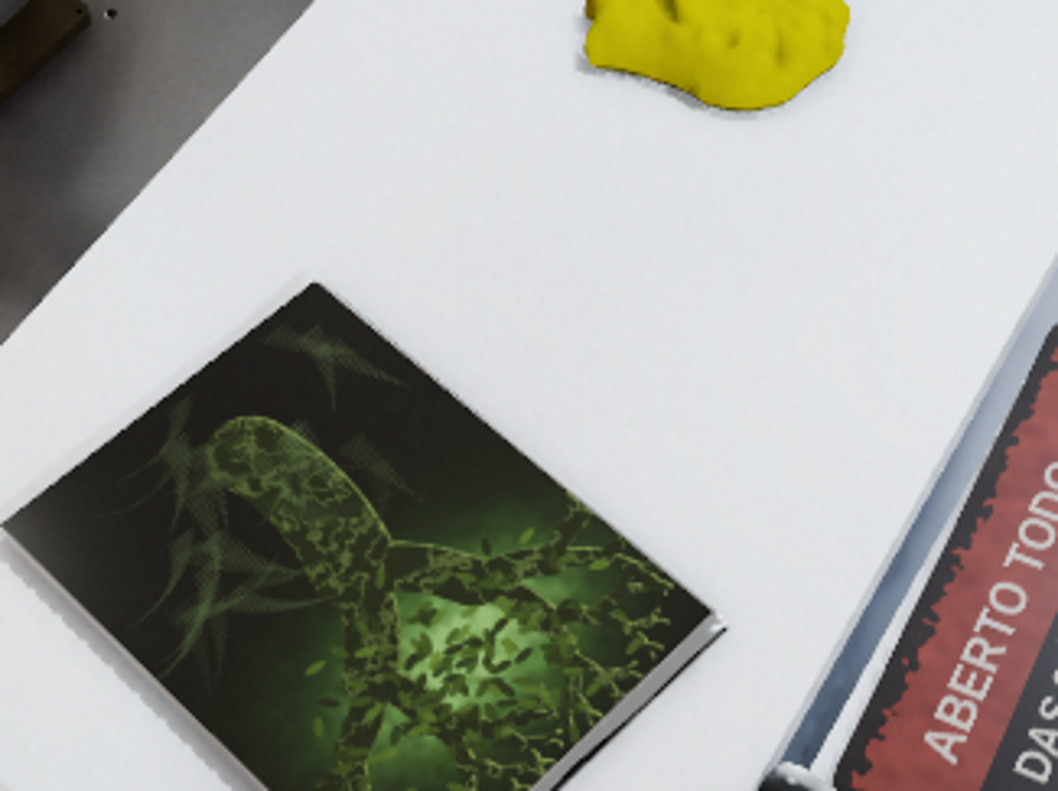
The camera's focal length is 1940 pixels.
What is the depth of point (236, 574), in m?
0.938
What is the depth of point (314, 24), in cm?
114.5
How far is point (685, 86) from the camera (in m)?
1.111
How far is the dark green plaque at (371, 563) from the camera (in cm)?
94.5
